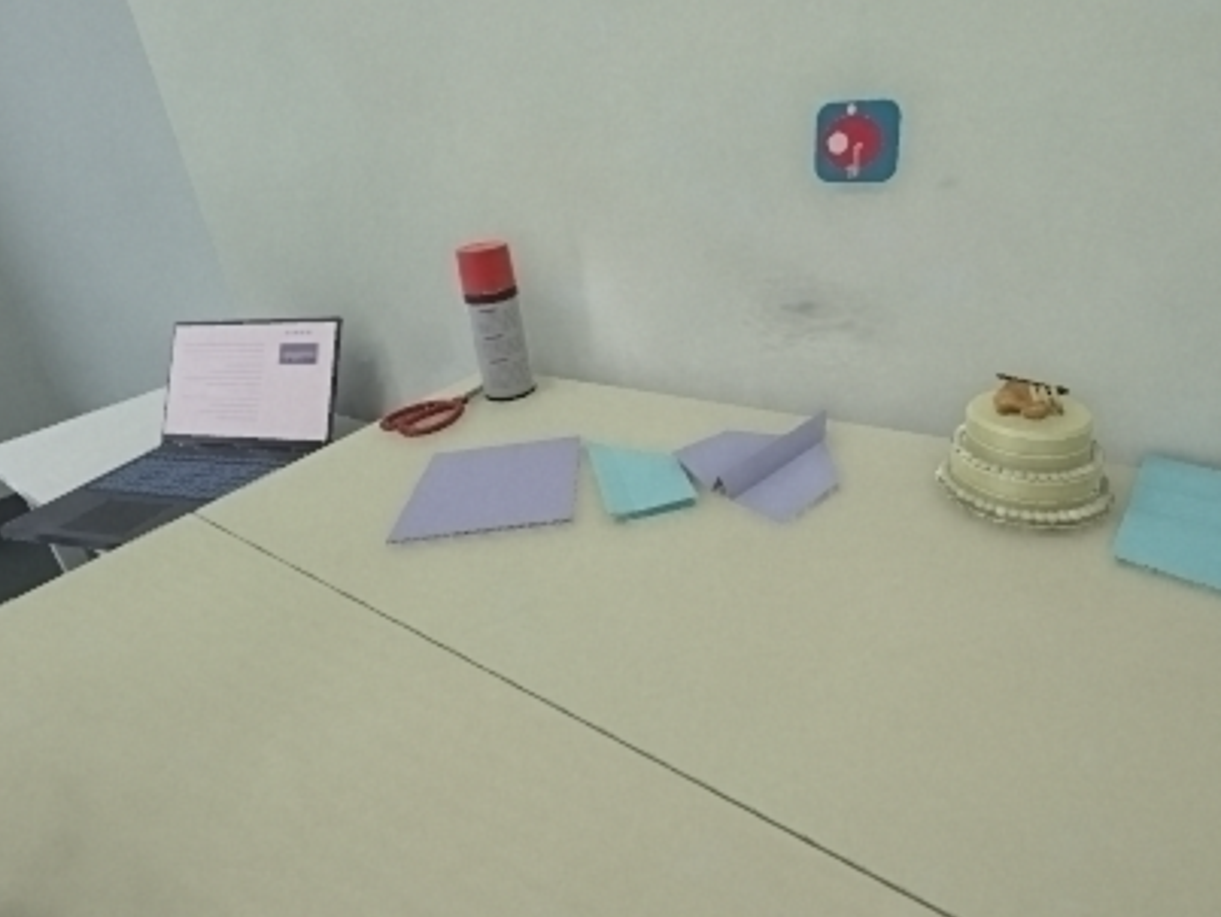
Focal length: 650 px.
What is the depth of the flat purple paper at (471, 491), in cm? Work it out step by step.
Real size ≈ 14.5 cm
Edges: (410, 499), (576, 478)
Size in the image = √((576 − 410)² + (499 − 478)²) = 167 px
Distance = focal length × real size ÷ size in the image = 650 × 14.5 ÷ 167 = 56.4 cm
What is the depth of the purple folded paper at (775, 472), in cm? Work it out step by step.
Real size ≈ 10.6 cm
Edges: (708, 487), (831, 461)
Size in the image = √((831 − 708)² + (487 − 461)²) = 126 px
Distance = focal length × real size ÷ size in the image = 650 × 10.6 ÷ 126 = 54.7 cm
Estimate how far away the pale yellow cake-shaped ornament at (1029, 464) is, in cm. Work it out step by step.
Real size ≈ 9.7 cm
Edges: (1017, 525), (1047, 385)
Size in the image = √((1047 − 1017)² + (525 − 385)²) = 143 px
Distance = focal length × real size ÷ size in the image = 650 × 9.7 ÷ 143 = 44.1 cm
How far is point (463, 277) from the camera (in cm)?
71.1
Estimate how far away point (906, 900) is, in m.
0.24
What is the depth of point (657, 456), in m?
0.57
